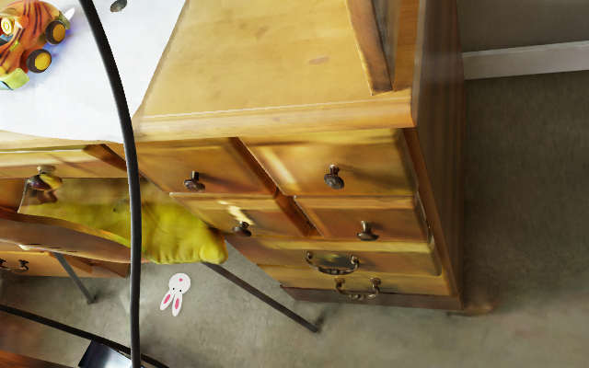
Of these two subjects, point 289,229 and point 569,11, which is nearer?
point 289,229

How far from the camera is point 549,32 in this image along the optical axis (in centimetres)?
117.8

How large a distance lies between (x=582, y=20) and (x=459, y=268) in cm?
58.9

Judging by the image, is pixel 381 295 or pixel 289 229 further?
pixel 381 295

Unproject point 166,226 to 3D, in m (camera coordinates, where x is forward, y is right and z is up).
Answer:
(0.882, -0.211, -0.070)

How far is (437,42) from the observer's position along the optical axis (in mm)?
729

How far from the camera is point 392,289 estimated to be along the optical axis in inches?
40.82

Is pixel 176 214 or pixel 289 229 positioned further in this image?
pixel 176 214

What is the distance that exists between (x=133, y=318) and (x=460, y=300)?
0.911 meters

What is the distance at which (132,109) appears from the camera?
57.1 cm

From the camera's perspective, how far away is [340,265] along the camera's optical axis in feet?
3.007

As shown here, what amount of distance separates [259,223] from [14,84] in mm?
369

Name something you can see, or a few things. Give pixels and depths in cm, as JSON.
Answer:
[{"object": "white rabbit", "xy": [180, 286], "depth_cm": 136.1}, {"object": "pedestal drawer", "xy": [298, 247], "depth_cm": 87.5}, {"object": "wooden furniture", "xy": [40, 235], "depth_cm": 71.7}]

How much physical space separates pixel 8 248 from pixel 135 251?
45.10 inches

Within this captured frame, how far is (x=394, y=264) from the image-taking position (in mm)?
860

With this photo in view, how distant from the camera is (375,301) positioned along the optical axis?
114.4 centimetres

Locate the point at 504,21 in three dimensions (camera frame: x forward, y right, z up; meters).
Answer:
(1.168, 0.458, 0.354)

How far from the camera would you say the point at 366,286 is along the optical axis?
1045mm
